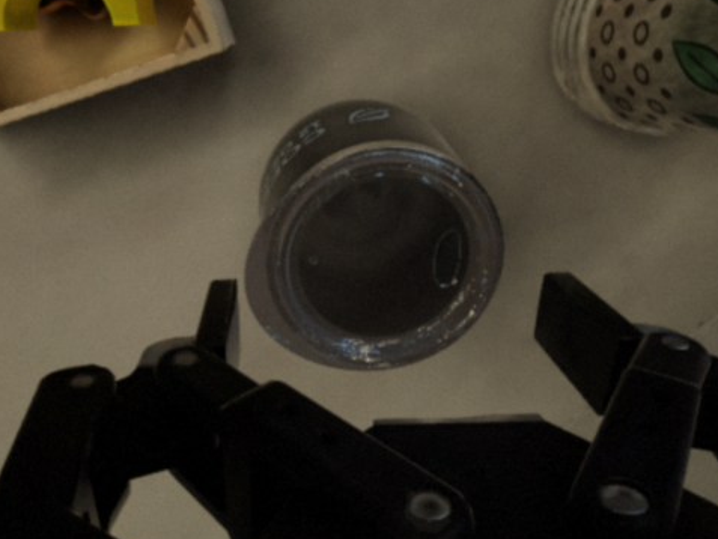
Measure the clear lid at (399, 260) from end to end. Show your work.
Real size: about 8.3 cm
Opposite edges: (245, 260), (501, 260)
Size in the image = 501 - 245 = 256 px
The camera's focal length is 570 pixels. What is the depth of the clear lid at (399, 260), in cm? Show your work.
Depth = focal length * real size / size in the image = 570 * 8.3 / 256 = 18.5 cm
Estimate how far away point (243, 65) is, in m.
0.270
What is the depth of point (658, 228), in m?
0.312
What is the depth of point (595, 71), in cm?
24.1
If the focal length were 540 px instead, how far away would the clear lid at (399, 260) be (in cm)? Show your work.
Depth = focal length * real size / size in the image = 540 * 8.3 / 256 = 17.5 cm
